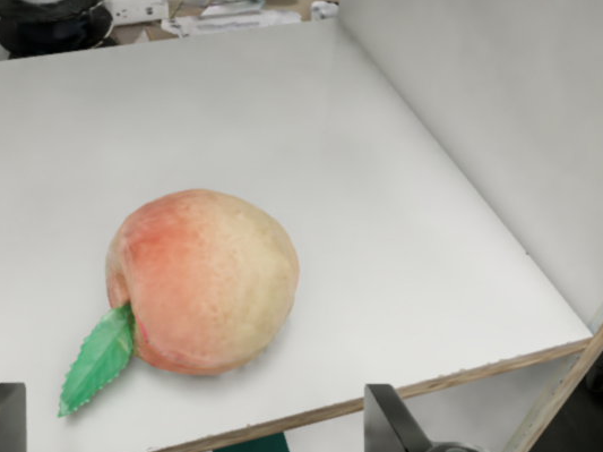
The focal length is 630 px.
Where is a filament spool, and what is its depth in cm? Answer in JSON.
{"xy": [13, 35], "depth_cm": 105.0}
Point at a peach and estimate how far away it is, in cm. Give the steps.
Pixel: (166, 291)
Edges: (142, 206), (188, 374)
Span in the image = √((188 − 142)² + (374 − 206)²) = 174 px
Physical span ≈ 6.4 cm
Distance = focal length × physical span / span in the image = 630 × 6.4 / 174 = 23.2 cm
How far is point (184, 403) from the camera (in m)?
0.249
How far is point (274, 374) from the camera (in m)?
0.259
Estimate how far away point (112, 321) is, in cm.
24.5
